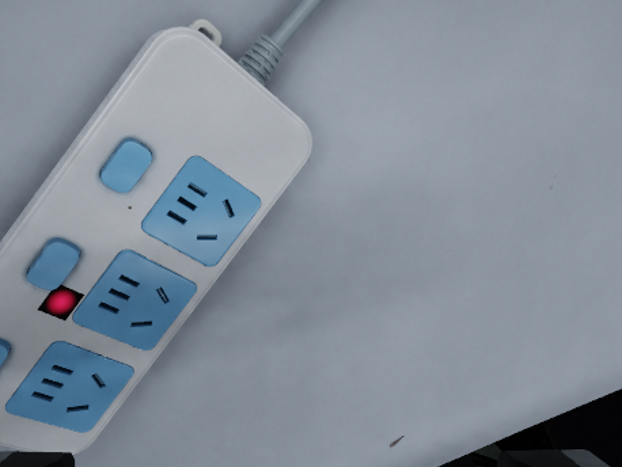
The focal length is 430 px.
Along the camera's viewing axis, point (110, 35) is 6 inches out.
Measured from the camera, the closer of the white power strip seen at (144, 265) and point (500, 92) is the white power strip seen at (144, 265).
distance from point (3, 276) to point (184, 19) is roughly 4 inches
